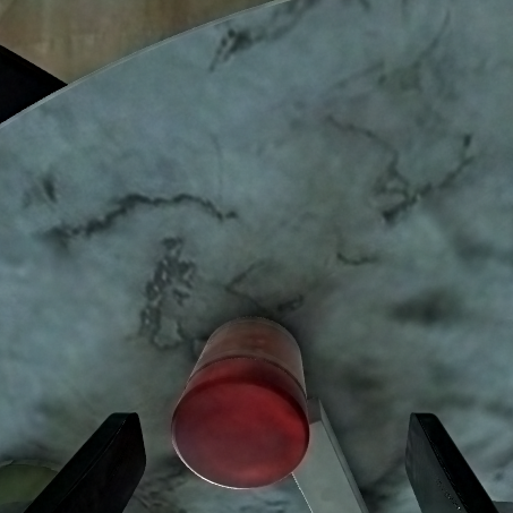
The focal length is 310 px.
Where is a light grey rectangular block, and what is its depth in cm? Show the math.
Pixel: (339, 504)
Opposite edges: (304, 497), (353, 476)
Apparent span = √((353 − 304)² + (497 − 476)²) = 53 px
Physical span ≈ 2.8 cm
Distance from the camera = focal length × physical span / apparent span = 310 × 2.8 / 53 = 16.4 cm
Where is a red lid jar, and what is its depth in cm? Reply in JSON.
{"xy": [253, 340], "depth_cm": 11.7}
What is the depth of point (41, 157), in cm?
12.3
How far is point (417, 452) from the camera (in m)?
0.09
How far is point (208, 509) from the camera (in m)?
0.17
